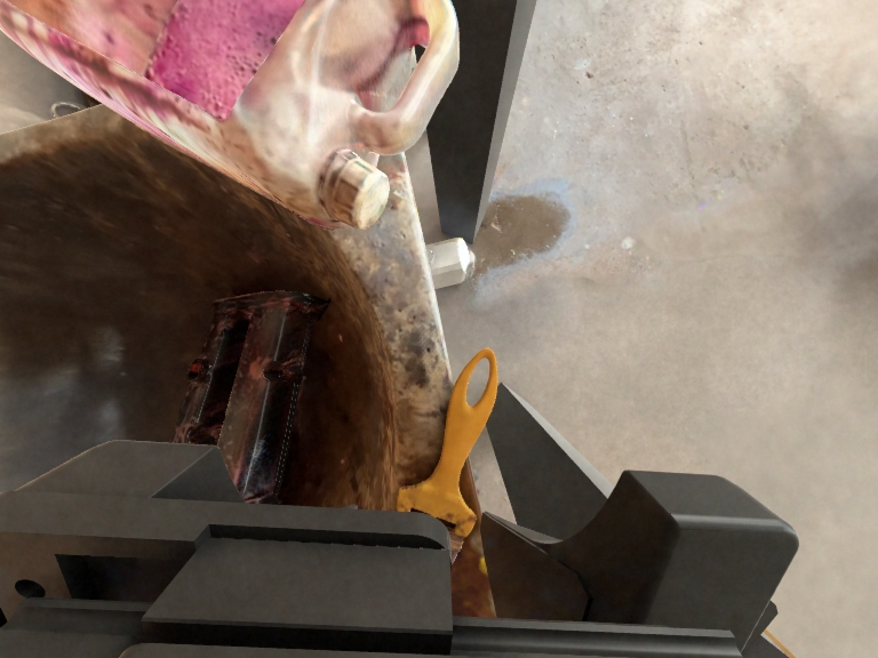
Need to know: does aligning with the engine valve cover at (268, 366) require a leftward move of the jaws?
Yes
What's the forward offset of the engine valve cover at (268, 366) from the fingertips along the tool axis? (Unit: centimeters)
25.4 centimeters
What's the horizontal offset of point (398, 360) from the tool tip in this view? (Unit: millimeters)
Left: 29 millimeters
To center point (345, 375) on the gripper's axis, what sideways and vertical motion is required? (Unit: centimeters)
Left: 16.7 centimeters, then down: 9.4 centimeters
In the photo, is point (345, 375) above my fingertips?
Yes
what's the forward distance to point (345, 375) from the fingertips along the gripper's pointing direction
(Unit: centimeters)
37.1 centimeters
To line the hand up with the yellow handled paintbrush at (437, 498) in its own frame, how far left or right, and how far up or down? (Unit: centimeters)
Right: 0.8 centimeters, then down: 8.9 centimeters
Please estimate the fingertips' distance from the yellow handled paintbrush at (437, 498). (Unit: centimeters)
12.9 centimeters
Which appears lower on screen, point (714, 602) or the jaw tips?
Point (714, 602)
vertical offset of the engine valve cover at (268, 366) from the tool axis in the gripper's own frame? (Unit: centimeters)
Down: 2.5 centimeters
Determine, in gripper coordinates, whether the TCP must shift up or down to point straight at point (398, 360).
Up
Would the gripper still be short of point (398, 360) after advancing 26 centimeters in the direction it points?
No
